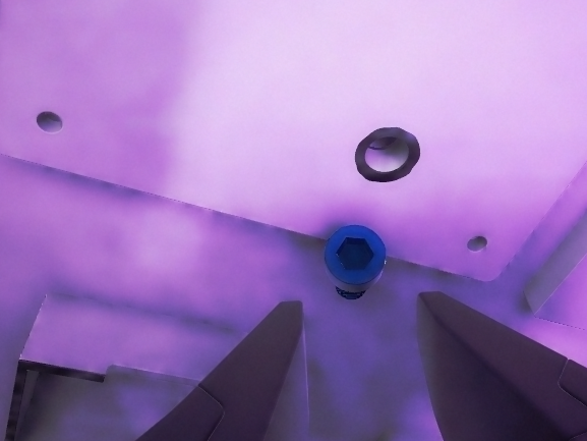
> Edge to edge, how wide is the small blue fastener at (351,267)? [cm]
1.3 centimeters
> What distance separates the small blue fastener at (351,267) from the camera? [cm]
12.3 centimeters
